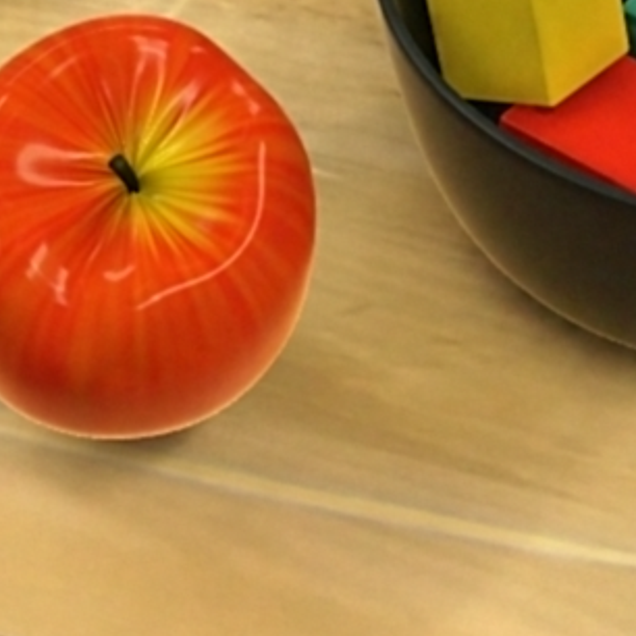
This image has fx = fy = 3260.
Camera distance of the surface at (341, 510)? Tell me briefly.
Depth: 0.672 m.
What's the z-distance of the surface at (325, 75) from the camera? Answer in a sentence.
The surface at (325, 75) sits about 0.768 m away.
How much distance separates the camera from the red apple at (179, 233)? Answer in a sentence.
It's roughly 0.626 m from the lens.
